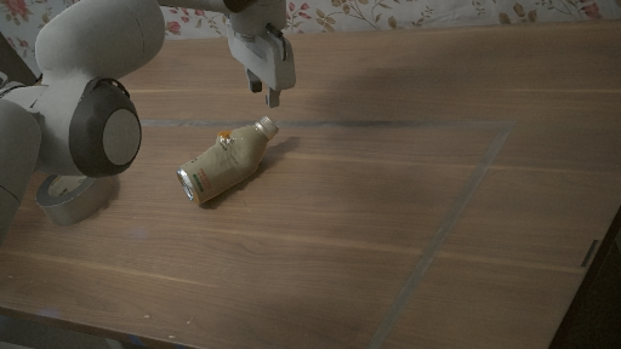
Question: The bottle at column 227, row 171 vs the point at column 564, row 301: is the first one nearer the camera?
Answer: no

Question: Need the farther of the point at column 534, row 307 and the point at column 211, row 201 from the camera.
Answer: the point at column 211, row 201

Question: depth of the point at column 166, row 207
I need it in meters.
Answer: 1.86 m

